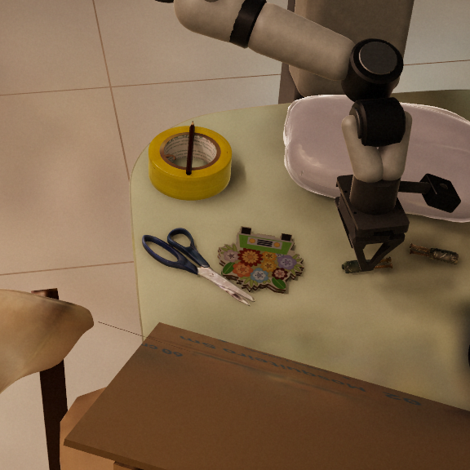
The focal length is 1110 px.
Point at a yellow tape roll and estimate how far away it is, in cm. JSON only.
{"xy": [197, 183], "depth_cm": 152.6}
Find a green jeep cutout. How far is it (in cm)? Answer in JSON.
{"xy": [250, 267], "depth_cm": 144.3}
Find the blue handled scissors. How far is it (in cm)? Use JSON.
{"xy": [199, 271], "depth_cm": 143.6}
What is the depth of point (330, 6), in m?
1.65
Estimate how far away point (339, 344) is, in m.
1.36
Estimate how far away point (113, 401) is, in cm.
103.7
